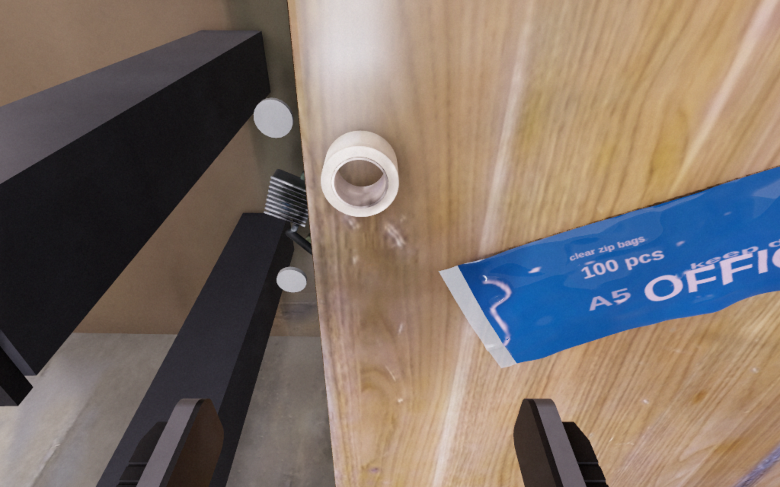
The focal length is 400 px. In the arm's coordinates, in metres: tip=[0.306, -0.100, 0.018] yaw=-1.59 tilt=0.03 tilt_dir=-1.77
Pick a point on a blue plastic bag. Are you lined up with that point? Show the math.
Blue plastic bag: at (723, 253)
Spot straight below the gripper: (372, 206)
Error right in the picture ≈ 0.223 m
Error up in the picture ≈ -0.049 m
Picture right, in the arm's axes = (cos(yaw), sin(yaw)) = (cos(-1.59), sin(-1.59)) = (-0.019, -1.000)
Picture up, in the arm's axes = (-sin(yaw), cos(yaw)) = (1.000, -0.019)
Move = error right · picture right + error up · picture up = 0.223 · (-0.019, -1.000) + (-0.049) · (1.000, -0.019) = (-0.053, -0.222) m
Goal = tip + move = (0.306, -0.100) + (-0.053, -0.222) = (0.253, -0.322) m
Length of the move = √((-0.053)² + (-0.222)²) = 0.228 m
Lined up (within 0.02 m)? 0.228 ≥ 0.02, so no
